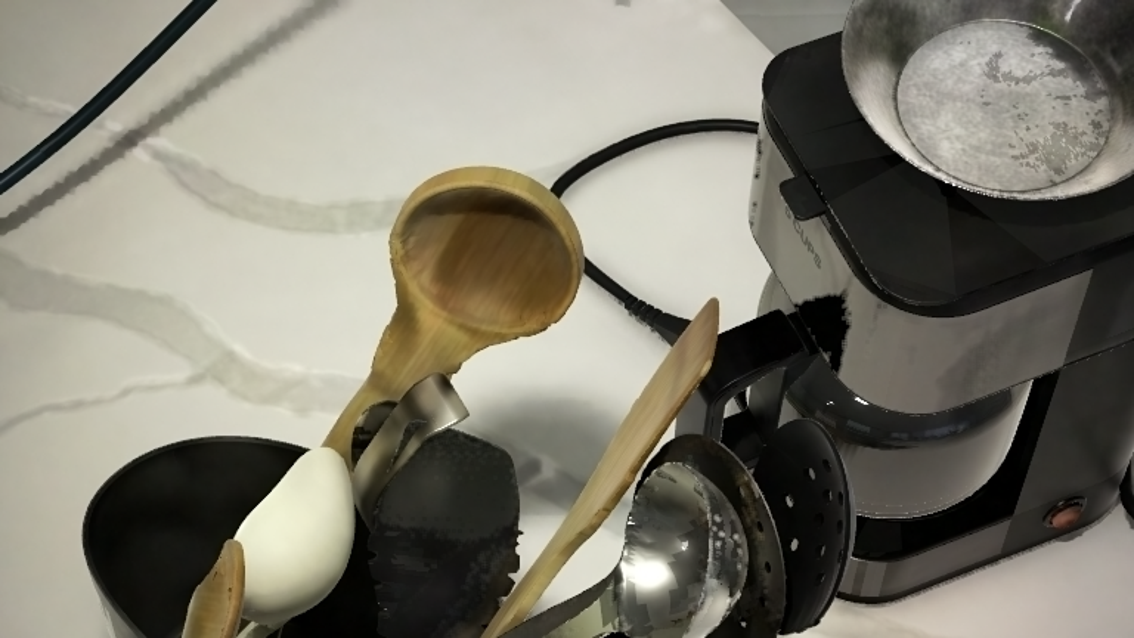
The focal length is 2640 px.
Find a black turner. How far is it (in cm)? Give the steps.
Pixel: (437, 560)
Endpoints: (373, 533), (524, 533)
Size in pixels = 524 − 373 = 151 px
Actual size ≈ 5.9 cm
Distance from the camera = focal length × actual size ÷ size in pixels = 2640 × 5.9 ÷ 151 = 103.2 cm
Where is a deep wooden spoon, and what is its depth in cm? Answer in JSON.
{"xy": [526, 268], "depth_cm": 99.3}
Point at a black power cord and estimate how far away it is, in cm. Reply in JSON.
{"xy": [628, 143], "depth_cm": 135.4}
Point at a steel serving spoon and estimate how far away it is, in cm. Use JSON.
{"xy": [696, 532], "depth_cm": 94.6}
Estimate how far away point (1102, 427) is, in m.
1.157
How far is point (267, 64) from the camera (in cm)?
138.7
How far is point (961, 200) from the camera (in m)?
1.033
